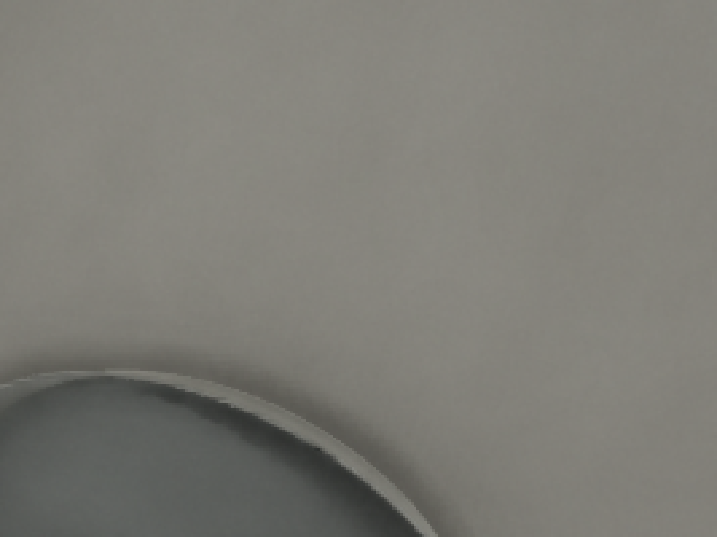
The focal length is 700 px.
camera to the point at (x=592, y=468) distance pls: Around 0.152 metres.
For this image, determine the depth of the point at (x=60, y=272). Around 0.166 metres.
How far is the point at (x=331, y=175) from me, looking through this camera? Around 0.150 metres.
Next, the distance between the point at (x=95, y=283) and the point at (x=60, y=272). Around 0.011 metres.
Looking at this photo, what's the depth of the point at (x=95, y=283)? Around 0.165 metres.
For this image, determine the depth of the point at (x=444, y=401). Around 0.156 metres.
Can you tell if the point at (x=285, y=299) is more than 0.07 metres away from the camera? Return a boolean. True
